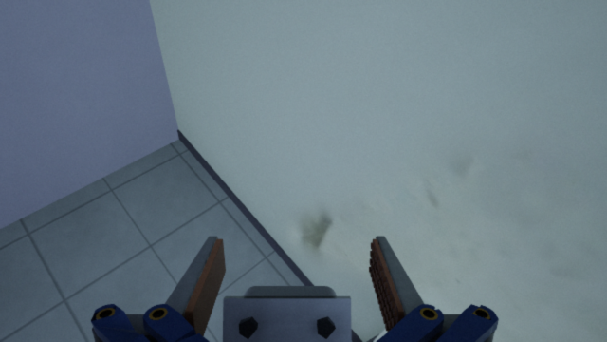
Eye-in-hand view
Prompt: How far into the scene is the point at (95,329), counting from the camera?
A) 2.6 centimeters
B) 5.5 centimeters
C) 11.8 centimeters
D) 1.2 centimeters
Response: C

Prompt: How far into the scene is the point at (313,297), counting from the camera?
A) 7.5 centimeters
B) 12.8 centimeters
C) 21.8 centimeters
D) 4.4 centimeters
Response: A

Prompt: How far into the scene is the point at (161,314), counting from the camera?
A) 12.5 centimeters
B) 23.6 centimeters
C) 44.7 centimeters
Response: A

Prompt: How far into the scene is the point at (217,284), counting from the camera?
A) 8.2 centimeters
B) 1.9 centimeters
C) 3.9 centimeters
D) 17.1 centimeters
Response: D

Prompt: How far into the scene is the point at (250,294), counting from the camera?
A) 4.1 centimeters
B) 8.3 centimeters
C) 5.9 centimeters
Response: B

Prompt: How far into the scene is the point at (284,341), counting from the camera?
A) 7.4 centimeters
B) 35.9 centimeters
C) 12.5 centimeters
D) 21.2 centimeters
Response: A

